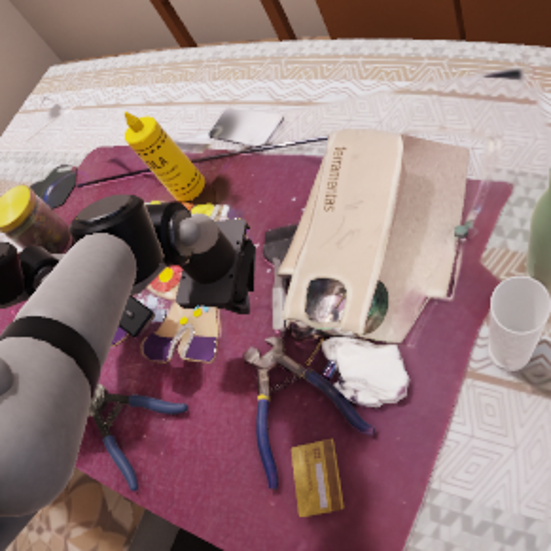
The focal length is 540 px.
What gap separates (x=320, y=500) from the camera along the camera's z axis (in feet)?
1.933

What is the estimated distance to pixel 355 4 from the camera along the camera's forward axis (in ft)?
5.047

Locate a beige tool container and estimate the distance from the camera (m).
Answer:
[385, 190], 0.679 m

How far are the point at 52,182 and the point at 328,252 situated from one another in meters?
0.687

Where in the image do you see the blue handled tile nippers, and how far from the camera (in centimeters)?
[97, 402], 74.6 centimeters

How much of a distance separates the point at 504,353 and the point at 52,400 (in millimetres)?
480

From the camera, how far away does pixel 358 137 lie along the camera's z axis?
724 millimetres

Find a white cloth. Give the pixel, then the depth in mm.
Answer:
(372,373), 618 mm

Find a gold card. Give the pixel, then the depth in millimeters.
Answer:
(320, 491), 595 millimeters

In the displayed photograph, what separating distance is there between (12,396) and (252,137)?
2.488 ft

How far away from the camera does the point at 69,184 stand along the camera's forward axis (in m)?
1.047

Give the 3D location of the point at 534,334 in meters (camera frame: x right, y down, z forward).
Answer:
(0.265, 0.058, 0.503)

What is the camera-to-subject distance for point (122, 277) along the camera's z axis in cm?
35.0

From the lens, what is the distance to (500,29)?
1.402 meters

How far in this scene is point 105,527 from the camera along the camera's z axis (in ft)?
4.914

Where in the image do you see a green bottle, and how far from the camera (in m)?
(544, 230), 0.515 m

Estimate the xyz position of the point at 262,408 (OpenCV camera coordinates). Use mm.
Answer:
(-15, 166, 659)

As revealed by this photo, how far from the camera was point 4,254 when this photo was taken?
55.7 centimetres

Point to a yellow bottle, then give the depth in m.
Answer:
(192, 180), 0.869 m
